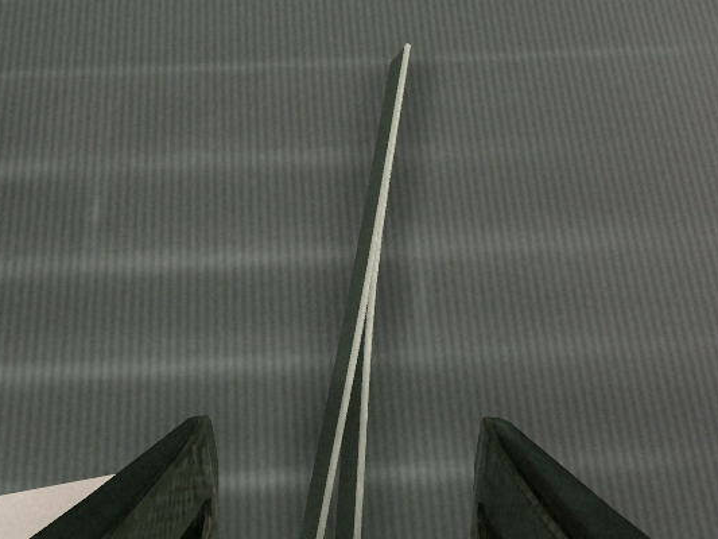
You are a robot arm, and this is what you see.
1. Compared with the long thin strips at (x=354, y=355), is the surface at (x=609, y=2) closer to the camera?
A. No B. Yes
A
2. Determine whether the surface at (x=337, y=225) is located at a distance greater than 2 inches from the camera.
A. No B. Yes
B
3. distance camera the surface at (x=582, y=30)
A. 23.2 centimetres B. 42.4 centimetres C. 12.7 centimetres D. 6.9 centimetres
C
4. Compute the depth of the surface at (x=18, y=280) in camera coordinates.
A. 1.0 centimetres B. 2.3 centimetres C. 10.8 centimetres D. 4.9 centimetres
C
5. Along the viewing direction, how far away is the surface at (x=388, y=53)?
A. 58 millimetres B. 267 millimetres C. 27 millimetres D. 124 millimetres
D
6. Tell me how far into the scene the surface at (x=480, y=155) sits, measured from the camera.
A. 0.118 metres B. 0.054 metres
A
